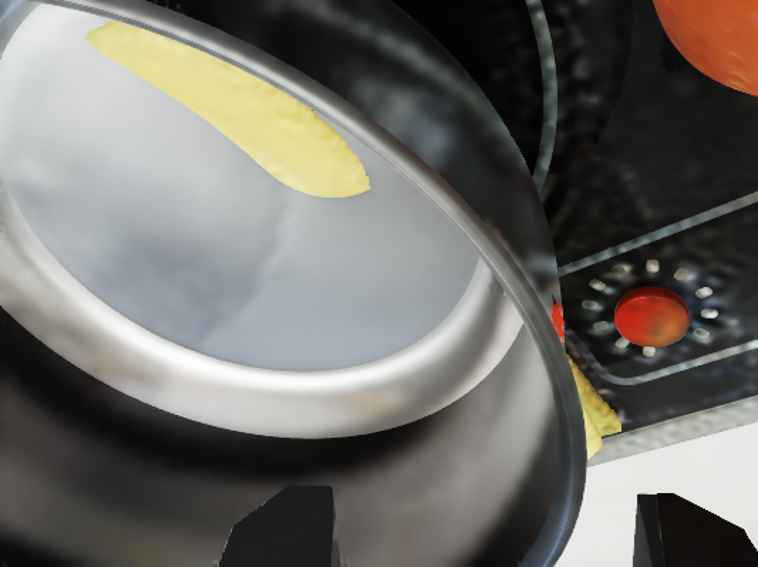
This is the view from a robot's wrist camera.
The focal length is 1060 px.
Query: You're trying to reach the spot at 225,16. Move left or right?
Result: Left
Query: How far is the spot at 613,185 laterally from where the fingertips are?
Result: Right 0.8 inches
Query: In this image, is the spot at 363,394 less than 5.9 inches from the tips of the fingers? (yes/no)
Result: Yes
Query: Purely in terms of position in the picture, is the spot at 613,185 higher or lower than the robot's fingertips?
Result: Higher
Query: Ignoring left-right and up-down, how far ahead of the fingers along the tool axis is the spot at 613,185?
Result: About 2.3 inches
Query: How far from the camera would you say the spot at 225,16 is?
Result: About 3.9 inches
